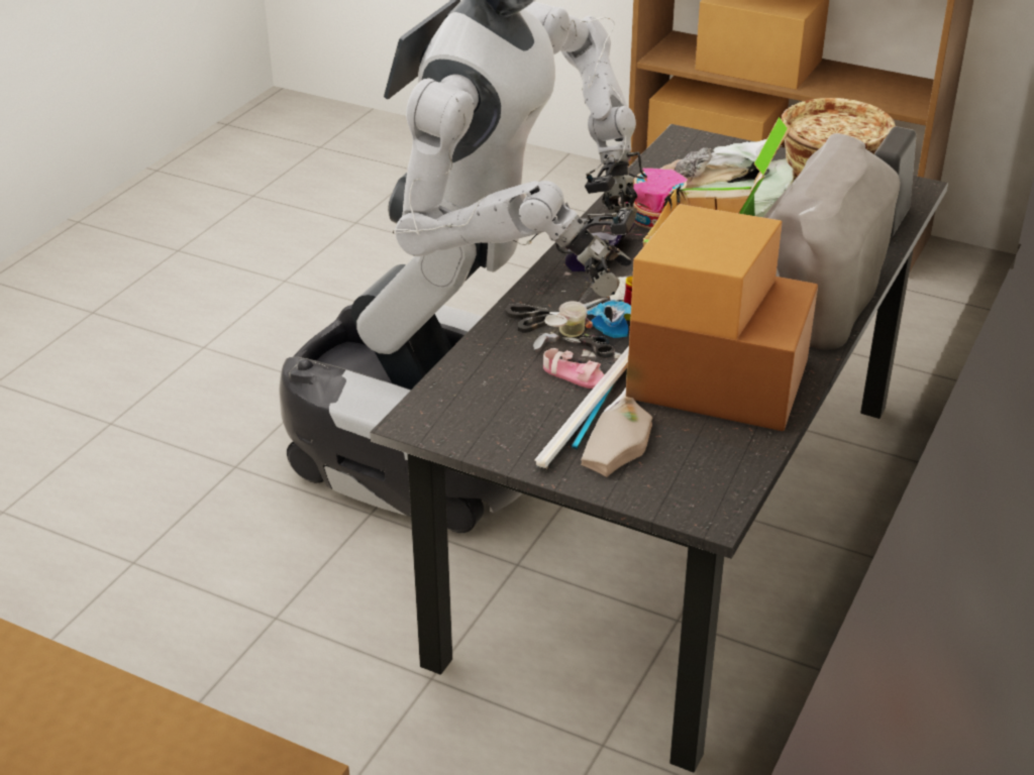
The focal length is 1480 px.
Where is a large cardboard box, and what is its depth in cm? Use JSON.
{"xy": [666, 374], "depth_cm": 313.5}
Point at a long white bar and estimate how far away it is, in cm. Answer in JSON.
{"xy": [612, 375], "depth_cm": 323.0}
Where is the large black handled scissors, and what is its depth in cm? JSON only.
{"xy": [544, 313], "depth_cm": 347.8}
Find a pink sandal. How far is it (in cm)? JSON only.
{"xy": [562, 369], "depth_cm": 328.2}
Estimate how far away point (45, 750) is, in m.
2.790
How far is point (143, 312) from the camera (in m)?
4.869
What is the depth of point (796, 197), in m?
3.318
